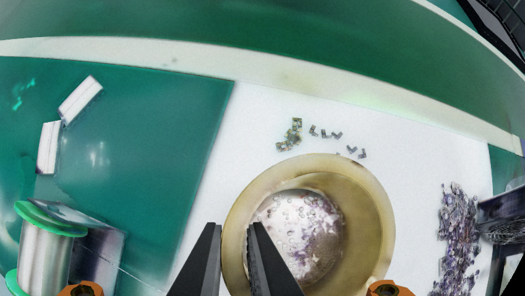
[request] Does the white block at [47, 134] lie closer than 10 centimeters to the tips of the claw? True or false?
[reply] False.
